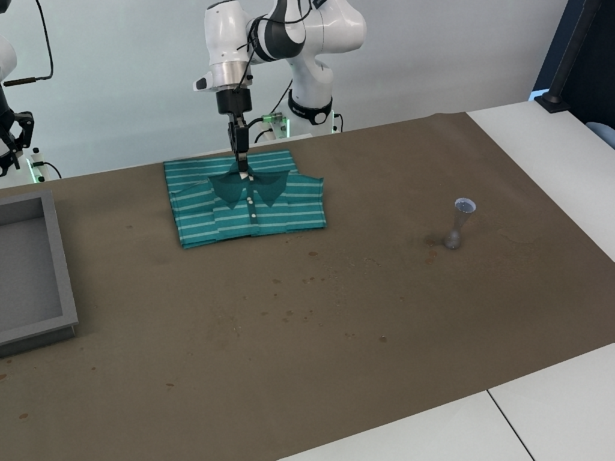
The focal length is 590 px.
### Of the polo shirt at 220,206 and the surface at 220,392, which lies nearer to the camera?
The surface at 220,392.

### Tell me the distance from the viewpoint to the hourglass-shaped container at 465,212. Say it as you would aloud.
One hundred twenty-three centimetres.

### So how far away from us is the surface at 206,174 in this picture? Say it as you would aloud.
One hundred forty-two centimetres.

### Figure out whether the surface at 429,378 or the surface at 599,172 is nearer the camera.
The surface at 429,378.

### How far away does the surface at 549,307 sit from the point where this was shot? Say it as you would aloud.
One hundred twenty-two centimetres.

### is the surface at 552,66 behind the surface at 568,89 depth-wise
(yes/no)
Yes.

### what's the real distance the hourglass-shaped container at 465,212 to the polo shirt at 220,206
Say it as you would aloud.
Fifty-three centimetres.

